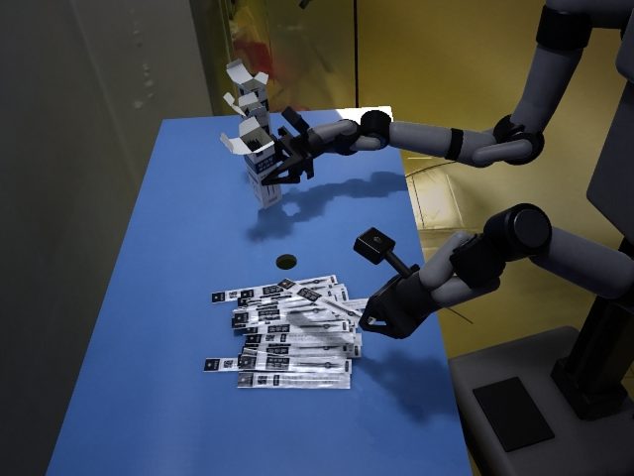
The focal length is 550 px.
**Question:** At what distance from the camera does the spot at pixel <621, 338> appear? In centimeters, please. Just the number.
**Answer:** 132.4

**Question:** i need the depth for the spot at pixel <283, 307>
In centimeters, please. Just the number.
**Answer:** 95.7

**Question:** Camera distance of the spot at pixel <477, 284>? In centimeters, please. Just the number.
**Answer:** 66.6

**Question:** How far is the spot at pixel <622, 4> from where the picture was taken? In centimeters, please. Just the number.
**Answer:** 90.6

